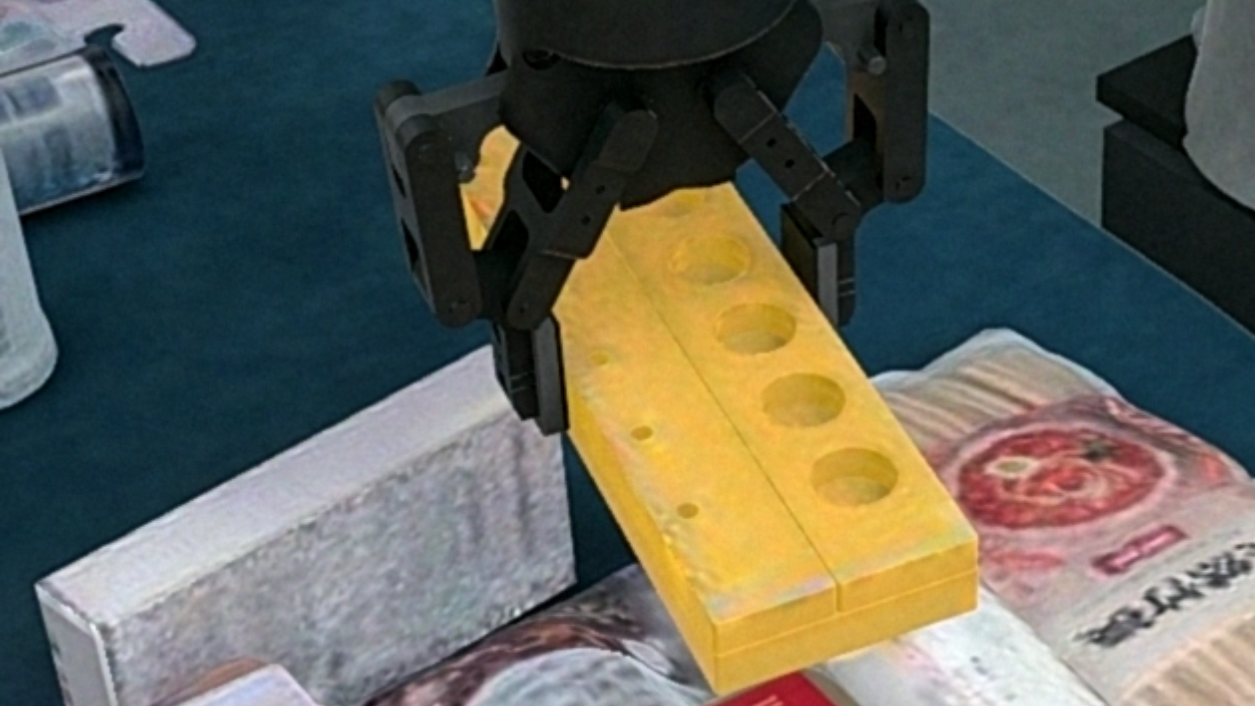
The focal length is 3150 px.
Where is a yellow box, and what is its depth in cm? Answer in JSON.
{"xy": [669, 344], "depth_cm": 81.0}
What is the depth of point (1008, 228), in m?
1.066
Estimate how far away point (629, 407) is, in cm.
79.1
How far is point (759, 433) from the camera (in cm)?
78.2
